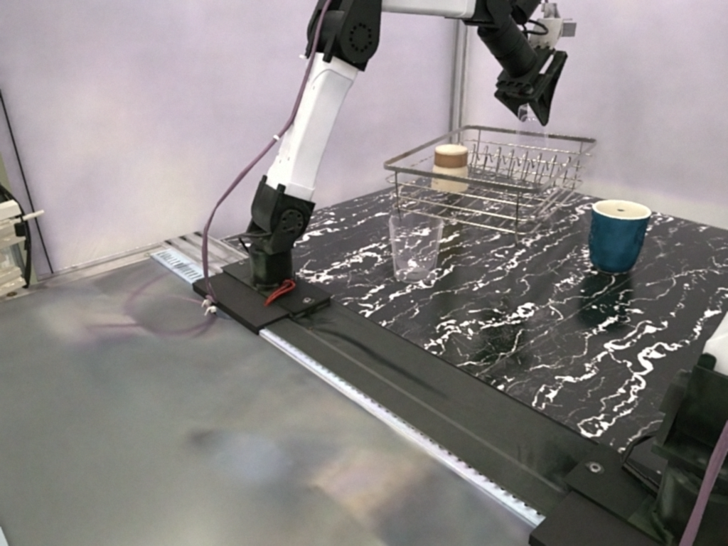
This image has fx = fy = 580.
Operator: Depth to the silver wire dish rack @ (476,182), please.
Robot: 100.3cm from the camera.
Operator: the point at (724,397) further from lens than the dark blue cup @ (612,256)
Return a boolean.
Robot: false
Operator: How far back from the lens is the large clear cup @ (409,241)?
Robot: I'd say 87.0cm.
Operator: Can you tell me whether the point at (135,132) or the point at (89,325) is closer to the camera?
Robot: The closer one is the point at (89,325).
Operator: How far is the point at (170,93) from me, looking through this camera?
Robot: About 101.2cm from the camera.
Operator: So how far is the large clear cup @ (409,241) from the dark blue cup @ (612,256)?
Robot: My estimate is 31.9cm.
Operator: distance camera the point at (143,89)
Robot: I'd estimate 97.9cm.
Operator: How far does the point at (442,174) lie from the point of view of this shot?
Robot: Its depth is about 103.4cm.
